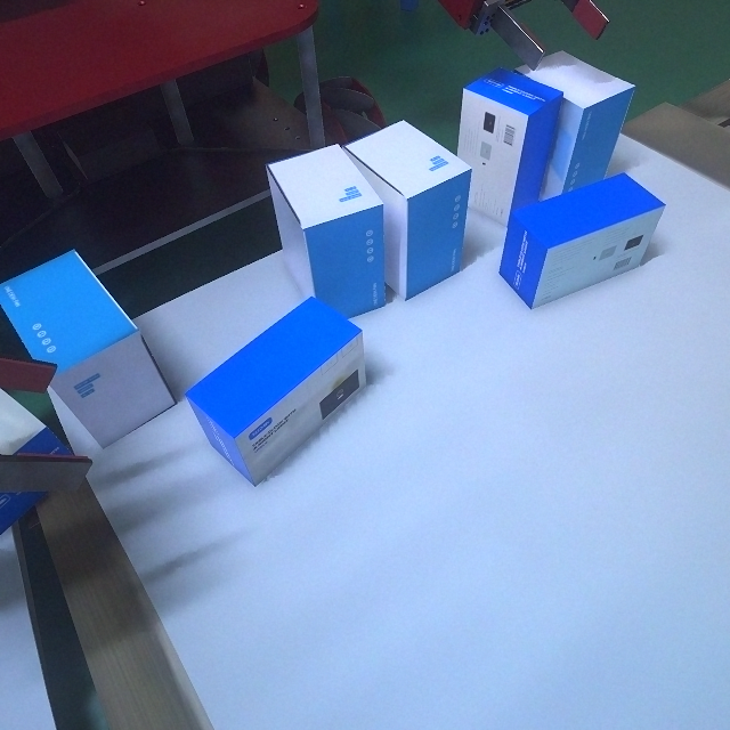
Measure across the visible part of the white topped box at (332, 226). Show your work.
Physical size ~ 19.5 cm
Opposite edges: (317, 149), (351, 317)
Size in pixels = sqrt((351 - 317)**2 + (317 - 149)**2) = 171 px
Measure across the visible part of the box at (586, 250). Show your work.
Physical size ~ 12.0 cm
Opposite edges: (564, 194), (599, 282)
Size in pixels = sqrt((599 - 564)**2 + (282 - 194)**2) = 95 px
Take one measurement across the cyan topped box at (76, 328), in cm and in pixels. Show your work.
Physical size ~ 19.5 cm
Opposite edges: (37, 265), (137, 428)
Size in pixels = sqrt((137 - 37)**2 + (428 - 265)**2) = 191 px
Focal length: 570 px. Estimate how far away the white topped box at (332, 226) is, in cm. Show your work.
Depth = focal length * physical size / size in pixels = 570 * 19.5 / 171 = 65.0 cm
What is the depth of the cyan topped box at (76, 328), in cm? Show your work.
Depth = focal length * physical size / size in pixels = 570 * 19.5 / 191 = 58.2 cm
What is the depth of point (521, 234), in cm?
64.9
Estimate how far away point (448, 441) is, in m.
0.585
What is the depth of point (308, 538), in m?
0.529
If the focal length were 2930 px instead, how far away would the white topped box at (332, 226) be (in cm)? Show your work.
Depth = focal length * physical size / size in pixels = 2930 * 19.5 / 171 = 334.1 cm
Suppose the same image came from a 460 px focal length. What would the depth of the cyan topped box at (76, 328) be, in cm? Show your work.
Depth = focal length * physical size / size in pixels = 460 * 19.5 / 191 = 47.0 cm
